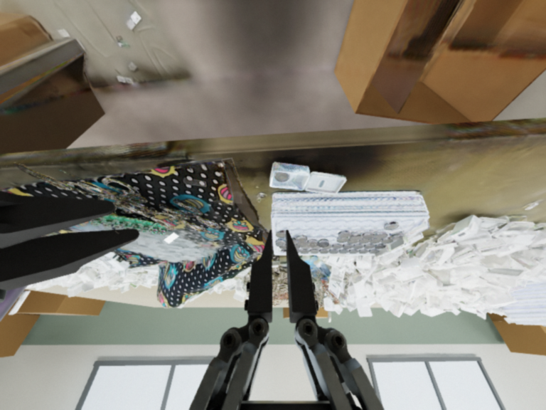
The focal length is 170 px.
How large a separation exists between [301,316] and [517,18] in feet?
2.829

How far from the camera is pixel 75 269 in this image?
0.321 ft

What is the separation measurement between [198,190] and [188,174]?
20 millimetres

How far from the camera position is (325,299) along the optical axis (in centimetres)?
34.5

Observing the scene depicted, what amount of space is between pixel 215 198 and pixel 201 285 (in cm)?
20.1

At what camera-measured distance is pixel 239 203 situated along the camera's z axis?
0.169m

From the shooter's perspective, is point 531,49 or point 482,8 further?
point 482,8

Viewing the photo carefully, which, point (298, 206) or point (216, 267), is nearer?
point (298, 206)

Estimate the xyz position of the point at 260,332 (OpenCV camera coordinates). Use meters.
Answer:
(-0.006, 0.057, 0.078)

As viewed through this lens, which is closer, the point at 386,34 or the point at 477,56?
the point at 386,34

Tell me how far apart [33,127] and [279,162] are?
0.899 meters

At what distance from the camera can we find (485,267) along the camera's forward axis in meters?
0.216

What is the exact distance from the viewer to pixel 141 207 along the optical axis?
0.525 feet

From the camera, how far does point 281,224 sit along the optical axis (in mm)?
157

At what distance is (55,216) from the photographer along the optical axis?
0.073 m

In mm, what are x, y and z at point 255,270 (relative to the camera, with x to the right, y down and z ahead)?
(-10, 39, 104)

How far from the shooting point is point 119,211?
177 mm
